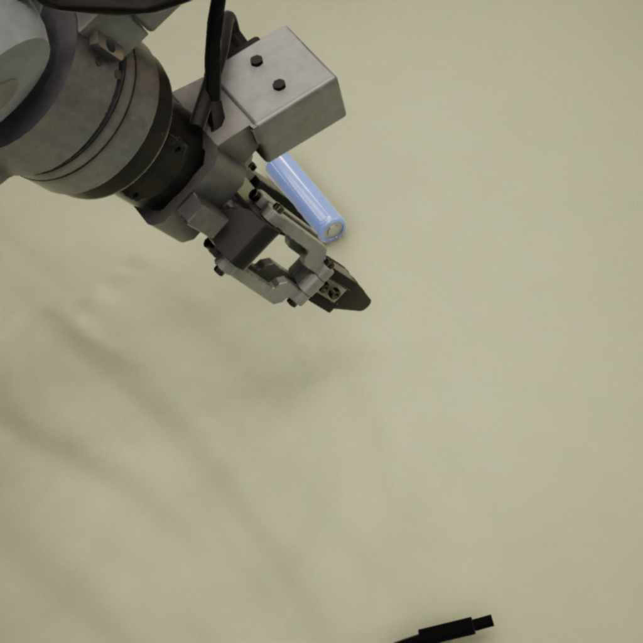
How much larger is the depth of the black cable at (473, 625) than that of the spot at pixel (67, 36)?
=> 11.9 cm
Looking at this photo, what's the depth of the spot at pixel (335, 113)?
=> 72.6 cm
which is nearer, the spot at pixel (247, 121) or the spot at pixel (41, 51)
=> the spot at pixel (41, 51)
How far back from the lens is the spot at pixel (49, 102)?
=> 61.9 cm
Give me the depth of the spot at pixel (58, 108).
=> 62.0 cm
